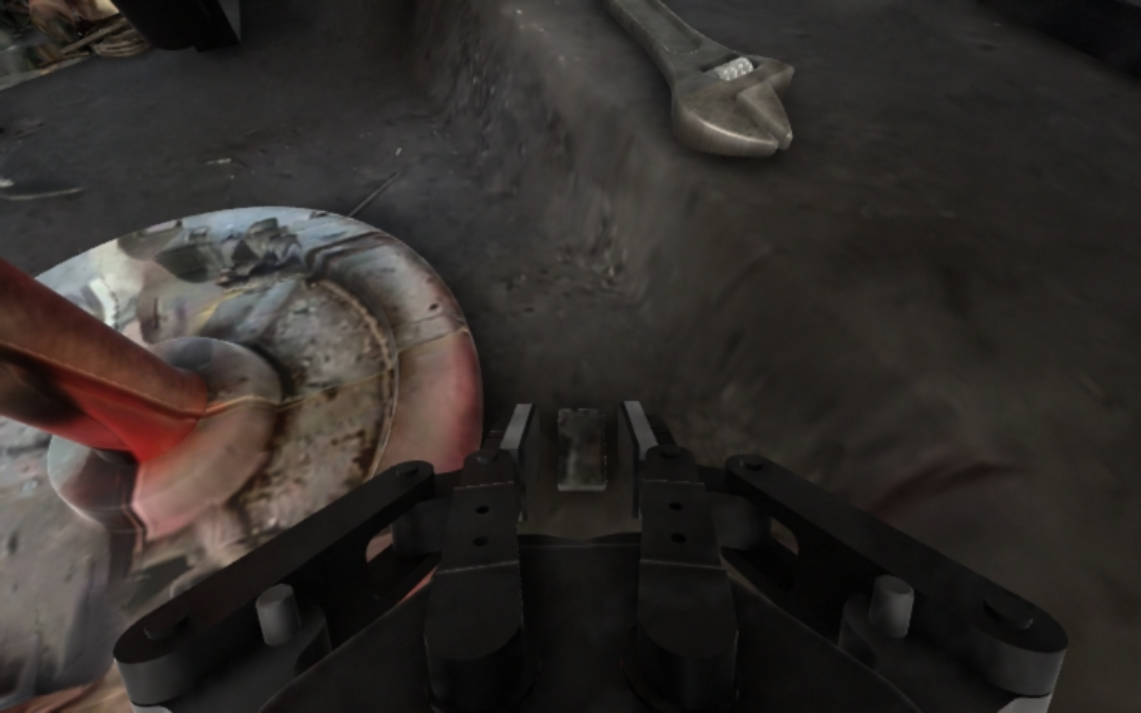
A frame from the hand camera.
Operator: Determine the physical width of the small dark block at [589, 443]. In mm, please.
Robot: ~17 mm
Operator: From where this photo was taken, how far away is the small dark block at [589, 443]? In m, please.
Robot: ~0.163 m
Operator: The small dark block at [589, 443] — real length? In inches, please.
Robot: ~1.2 in
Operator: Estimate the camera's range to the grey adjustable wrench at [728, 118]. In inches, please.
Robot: ~6.3 in
